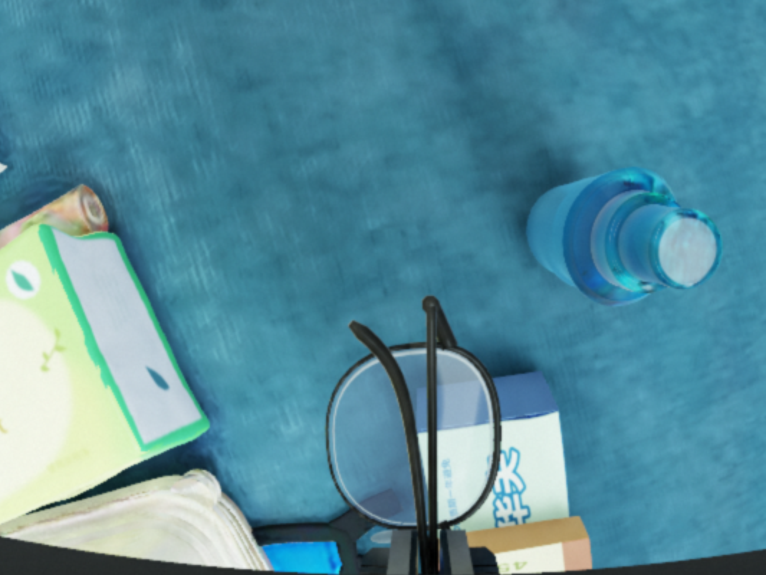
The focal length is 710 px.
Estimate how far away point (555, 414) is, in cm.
25.7
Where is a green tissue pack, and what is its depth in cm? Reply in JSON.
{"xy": [33, 423], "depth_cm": 24.0}
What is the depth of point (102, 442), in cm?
24.0
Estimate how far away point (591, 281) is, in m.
0.201
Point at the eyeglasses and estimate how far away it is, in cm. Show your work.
Position in the image: (423, 426)
Endpoints: (324, 434), (501, 434)
Apparent span = 501 − 324 = 177 px
Real span ≈ 4.6 cm
Depth = focal length × real span ÷ apparent span = 710 × 4.6 ÷ 177 = 18.5 cm
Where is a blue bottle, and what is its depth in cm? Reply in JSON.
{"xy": [648, 235], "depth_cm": 15.5}
